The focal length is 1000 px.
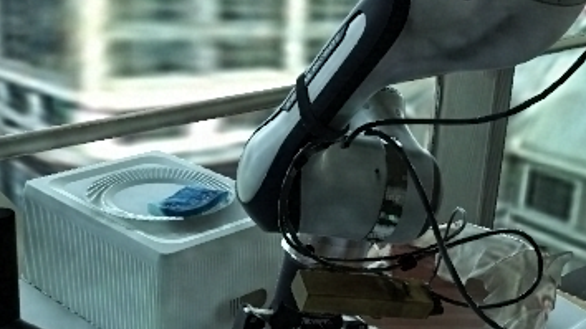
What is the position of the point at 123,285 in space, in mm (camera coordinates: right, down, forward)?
(-232, 165, 1352)

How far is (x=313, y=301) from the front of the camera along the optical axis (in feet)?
2.982

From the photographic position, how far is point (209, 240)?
133.5 cm

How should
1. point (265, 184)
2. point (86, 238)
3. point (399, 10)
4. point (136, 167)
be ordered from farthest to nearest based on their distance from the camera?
point (136, 167) > point (86, 238) > point (265, 184) > point (399, 10)

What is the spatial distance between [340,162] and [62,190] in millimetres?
751

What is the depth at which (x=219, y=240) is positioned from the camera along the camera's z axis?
1.345 m

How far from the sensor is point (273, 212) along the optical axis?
2.760ft

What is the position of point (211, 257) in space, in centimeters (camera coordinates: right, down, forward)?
(-11.0, 12.4, 133.5)

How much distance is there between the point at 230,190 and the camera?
1492 mm

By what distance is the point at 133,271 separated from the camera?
4.361 ft

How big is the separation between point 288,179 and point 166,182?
2.475 ft

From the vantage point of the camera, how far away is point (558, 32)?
0.731 metres

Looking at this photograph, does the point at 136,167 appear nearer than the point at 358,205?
No

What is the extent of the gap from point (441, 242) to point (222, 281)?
63.4 centimetres

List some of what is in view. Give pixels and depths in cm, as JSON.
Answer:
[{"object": "white plate", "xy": [156, 182], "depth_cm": 154.4}]

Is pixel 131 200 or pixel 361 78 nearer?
pixel 361 78

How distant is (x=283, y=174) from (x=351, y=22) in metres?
0.136

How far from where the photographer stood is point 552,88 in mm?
725
